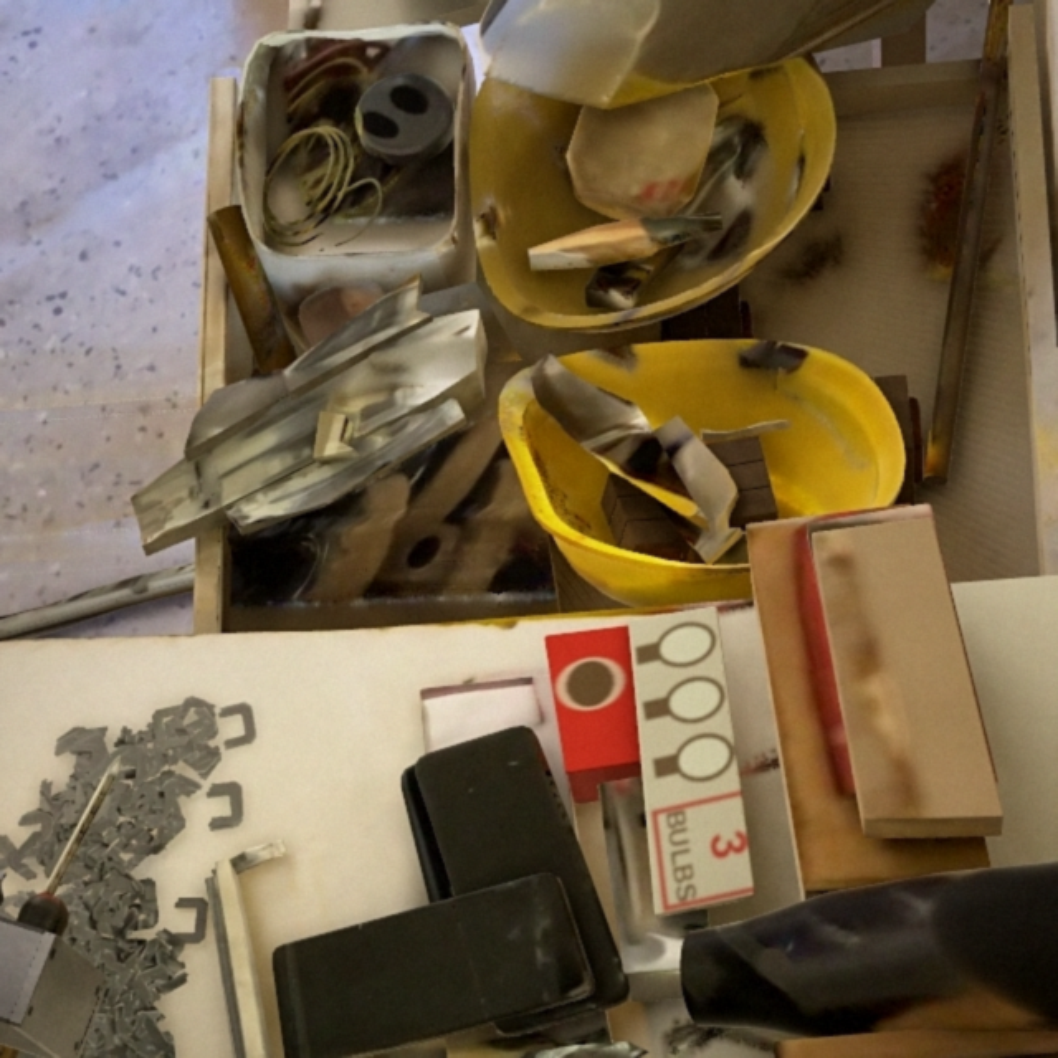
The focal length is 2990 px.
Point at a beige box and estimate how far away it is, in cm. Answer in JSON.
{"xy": [916, 795], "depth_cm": 142.2}
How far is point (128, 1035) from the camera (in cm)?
154.2
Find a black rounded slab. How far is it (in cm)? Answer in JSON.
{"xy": [488, 837], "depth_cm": 153.5}
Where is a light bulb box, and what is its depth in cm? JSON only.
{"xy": [693, 853], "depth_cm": 150.0}
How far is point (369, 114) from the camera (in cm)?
196.3
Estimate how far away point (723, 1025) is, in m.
1.449
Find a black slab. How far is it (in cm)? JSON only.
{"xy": [506, 964], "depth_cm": 149.4}
